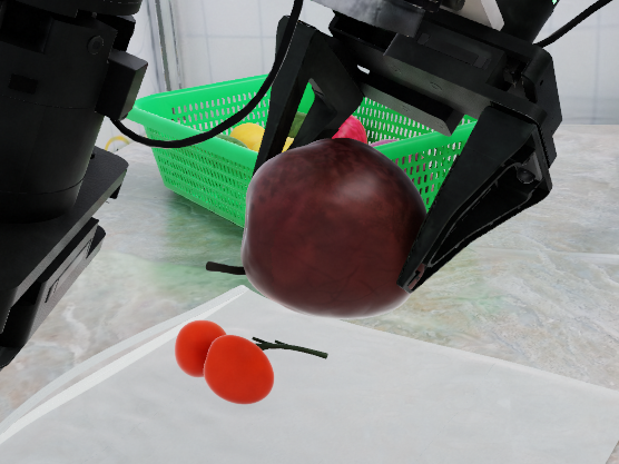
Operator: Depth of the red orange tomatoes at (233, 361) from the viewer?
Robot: 18 inches
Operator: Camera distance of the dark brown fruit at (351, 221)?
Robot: 12 inches
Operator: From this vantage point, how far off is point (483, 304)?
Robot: 23 inches
